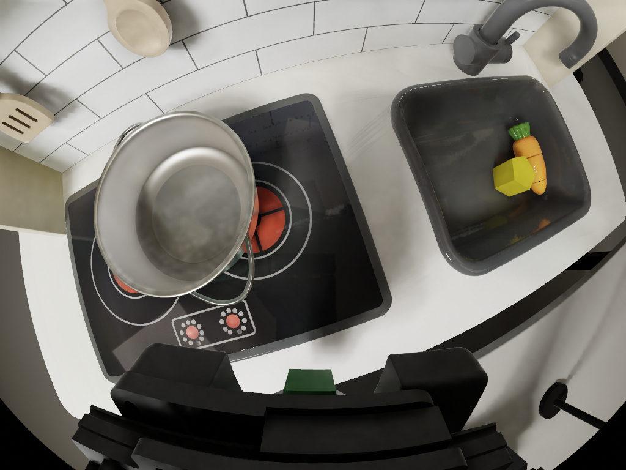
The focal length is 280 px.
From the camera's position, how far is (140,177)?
0.192 meters

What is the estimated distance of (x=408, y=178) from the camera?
0.212m

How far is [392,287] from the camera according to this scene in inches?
8.03

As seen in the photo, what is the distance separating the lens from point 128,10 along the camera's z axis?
88 millimetres

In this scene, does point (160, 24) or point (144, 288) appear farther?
point (144, 288)

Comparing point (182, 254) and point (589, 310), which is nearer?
point (182, 254)

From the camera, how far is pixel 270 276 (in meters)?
0.200

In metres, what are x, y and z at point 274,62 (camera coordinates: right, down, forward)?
(-0.033, -0.150, 0.208)

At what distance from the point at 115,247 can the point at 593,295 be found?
0.687 metres

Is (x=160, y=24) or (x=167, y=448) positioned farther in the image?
(x=160, y=24)

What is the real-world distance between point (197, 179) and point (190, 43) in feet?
0.350

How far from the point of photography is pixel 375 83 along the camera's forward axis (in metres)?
0.221

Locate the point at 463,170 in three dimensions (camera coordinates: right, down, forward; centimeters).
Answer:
(17.0, -7.3, 27.6)

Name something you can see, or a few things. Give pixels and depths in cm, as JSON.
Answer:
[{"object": "wooden slotted spatula", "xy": [25, 125], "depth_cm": 11.1}, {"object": "tap spout", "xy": [515, 8], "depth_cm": 12.8}, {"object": "silver pot", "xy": [179, 220], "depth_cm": 20.2}, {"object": "faucet", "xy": [477, 49], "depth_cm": 18.5}, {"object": "yellow block", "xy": [510, 172], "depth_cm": 24.2}, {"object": "wooden spoon", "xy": [150, 28], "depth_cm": 10.7}]

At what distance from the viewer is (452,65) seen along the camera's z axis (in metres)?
0.225

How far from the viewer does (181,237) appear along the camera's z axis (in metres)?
0.201

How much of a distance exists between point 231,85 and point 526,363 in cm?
53.2

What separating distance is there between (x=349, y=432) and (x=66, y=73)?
0.795 ft
